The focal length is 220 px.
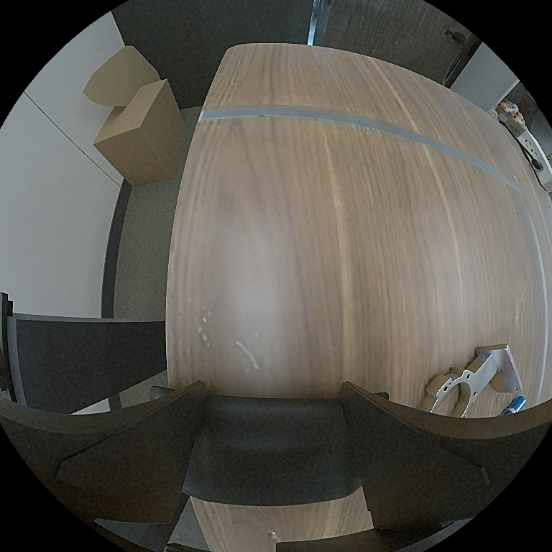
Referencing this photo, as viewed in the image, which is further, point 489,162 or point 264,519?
point 489,162

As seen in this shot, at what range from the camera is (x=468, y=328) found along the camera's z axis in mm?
121

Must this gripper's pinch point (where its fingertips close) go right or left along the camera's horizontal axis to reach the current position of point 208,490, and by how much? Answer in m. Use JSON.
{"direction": "left", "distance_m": 0.039}

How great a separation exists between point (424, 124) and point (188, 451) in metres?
0.338

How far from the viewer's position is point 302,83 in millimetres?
162

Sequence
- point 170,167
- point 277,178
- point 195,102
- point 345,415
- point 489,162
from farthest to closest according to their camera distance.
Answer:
point 195,102 > point 170,167 > point 489,162 > point 277,178 > point 345,415

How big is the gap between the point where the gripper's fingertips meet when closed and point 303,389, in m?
0.022

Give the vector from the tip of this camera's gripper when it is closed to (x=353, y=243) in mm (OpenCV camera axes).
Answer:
(51, -81, 27)

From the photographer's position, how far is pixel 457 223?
0.450ft

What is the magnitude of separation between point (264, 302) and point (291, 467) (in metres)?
0.098

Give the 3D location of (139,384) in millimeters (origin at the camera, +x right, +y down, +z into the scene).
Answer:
(-726, 581, 887)

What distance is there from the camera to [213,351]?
116 mm

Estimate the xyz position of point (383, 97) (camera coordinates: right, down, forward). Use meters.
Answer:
(0.123, -0.204, 0.165)

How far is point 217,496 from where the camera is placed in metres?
0.078

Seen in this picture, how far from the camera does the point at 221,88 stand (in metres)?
0.158

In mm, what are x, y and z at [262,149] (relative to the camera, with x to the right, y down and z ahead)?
(-10, -95, 142)

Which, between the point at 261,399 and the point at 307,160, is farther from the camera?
the point at 307,160

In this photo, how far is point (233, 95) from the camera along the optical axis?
0.508 ft

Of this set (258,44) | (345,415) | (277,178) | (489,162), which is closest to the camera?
(345,415)

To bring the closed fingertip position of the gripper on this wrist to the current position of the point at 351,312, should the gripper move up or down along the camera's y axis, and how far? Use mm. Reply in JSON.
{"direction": "up", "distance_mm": 38}

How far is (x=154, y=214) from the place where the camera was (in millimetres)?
1053

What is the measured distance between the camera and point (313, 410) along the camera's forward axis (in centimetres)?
9.9

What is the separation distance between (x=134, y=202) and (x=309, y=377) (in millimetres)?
1394

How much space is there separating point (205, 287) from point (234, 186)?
70 millimetres

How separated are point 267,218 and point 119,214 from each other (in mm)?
1294

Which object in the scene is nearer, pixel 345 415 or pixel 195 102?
pixel 345 415

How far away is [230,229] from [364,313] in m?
0.097
